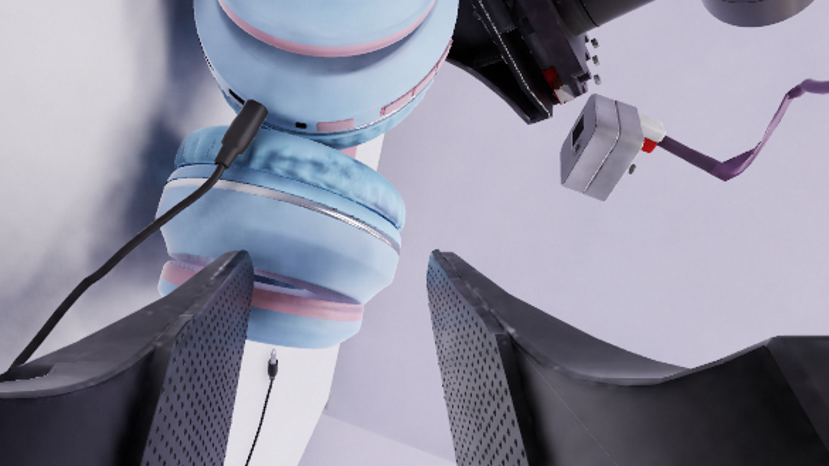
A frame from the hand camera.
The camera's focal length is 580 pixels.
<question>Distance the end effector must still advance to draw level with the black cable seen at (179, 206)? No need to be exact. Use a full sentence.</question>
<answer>Ignoring sideways offset, the black cable seen at (179, 206) is ahead of the fingertips along the gripper's axis by 1 cm.</answer>
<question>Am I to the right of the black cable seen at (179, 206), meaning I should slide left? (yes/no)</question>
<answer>Yes.</answer>
